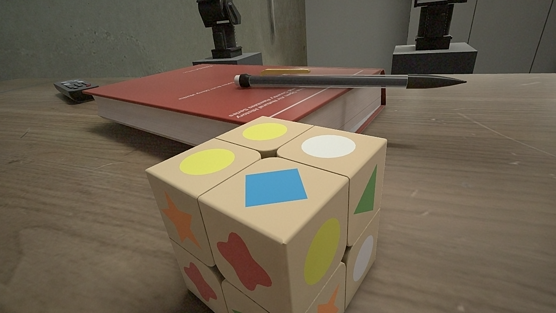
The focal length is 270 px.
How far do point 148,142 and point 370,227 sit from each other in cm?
20.1

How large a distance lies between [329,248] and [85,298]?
9.3 centimetres

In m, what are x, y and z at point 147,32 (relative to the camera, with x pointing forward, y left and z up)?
(1.095, 0.529, 0.499)

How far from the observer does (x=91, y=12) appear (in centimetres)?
89.6

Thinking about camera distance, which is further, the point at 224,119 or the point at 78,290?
the point at 224,119

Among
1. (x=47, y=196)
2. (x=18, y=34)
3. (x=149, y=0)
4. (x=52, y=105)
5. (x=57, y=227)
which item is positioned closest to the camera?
(x=57, y=227)

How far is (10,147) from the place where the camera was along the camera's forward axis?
9.76 inches

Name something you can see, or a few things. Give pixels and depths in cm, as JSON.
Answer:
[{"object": "mechanical pencil", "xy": [355, 79], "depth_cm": 17.4}, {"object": "puzzle cube", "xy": [281, 240], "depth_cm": 4.6}]

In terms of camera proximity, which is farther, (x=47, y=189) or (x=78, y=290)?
(x=47, y=189)

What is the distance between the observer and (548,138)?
0.171m

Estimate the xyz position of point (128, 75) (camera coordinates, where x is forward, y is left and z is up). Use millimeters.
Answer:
(1041, 574, 309)

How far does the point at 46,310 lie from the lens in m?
0.094

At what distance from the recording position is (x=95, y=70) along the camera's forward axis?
92.6cm

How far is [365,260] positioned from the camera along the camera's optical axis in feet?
0.292

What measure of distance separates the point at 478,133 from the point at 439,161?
2.15 inches

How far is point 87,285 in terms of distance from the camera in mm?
102

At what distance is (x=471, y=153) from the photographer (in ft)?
0.537

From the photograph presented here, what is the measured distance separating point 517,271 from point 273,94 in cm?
14.6
